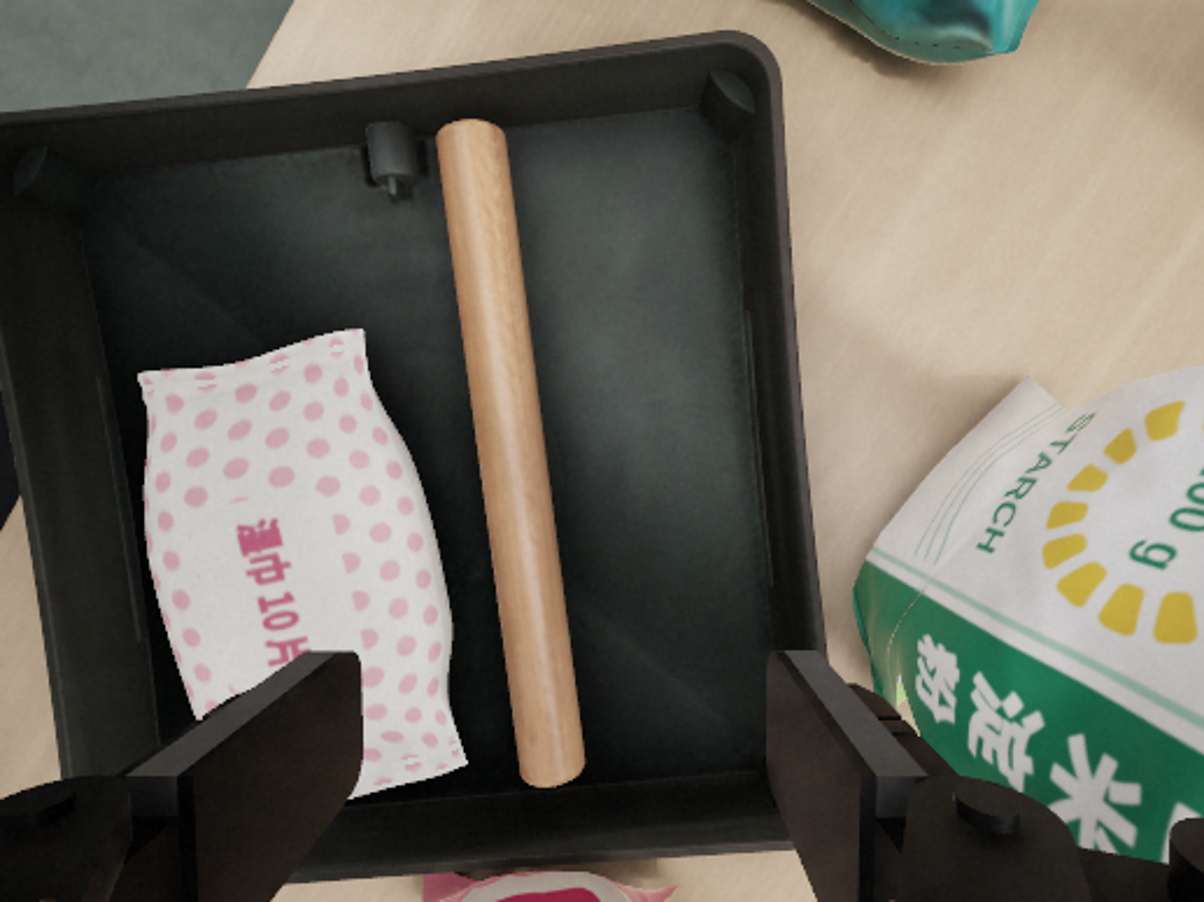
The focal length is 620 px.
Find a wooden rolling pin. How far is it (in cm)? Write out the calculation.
Location: (483, 306)
Endpoints: (468, 118), (557, 784)
Size in the image = √((557 − 468)² + (784 − 118)²) = 672 px
Actual size ≈ 23.9 cm
Depth = focal length × actual size ÷ size in the image = 620 × 23.9 ÷ 672 = 22.1 cm
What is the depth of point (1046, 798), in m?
0.145
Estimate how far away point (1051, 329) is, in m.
0.242
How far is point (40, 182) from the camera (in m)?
0.226
